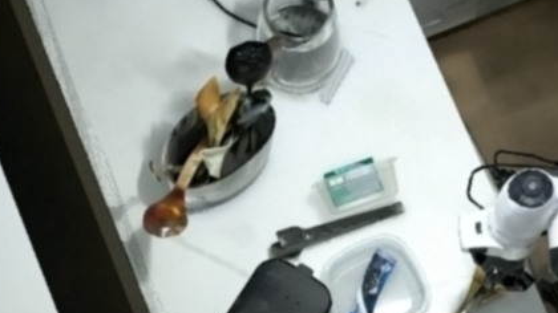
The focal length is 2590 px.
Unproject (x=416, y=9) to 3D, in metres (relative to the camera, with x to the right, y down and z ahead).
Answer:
(0.281, -0.300, 5.295)

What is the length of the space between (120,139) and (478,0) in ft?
3.636

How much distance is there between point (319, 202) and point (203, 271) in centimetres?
23.6

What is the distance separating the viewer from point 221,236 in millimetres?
4513

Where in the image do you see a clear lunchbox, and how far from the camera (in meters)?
(405, 287), 4.476 meters

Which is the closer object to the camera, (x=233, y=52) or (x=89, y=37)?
(x=233, y=52)

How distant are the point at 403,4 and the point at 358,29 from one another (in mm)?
94

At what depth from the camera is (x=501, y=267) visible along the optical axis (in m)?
4.239

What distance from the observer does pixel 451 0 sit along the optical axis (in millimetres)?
5316

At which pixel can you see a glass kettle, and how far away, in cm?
(311, 60), 444.9 cm

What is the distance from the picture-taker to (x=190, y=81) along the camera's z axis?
4605 mm

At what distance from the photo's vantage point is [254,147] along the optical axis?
14.955 ft

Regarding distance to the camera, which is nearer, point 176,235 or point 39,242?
point 176,235

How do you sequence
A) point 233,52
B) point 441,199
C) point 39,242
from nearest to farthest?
point 233,52 → point 441,199 → point 39,242

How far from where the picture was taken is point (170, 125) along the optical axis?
180.30 inches

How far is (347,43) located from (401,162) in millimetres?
244

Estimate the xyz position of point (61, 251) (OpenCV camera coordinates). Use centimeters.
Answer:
(-45.6, 20.0, 546.4)

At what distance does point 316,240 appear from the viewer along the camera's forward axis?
4.503 meters

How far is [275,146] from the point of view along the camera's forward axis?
4.563 m

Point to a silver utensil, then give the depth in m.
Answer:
(288, 251), 4.501 m
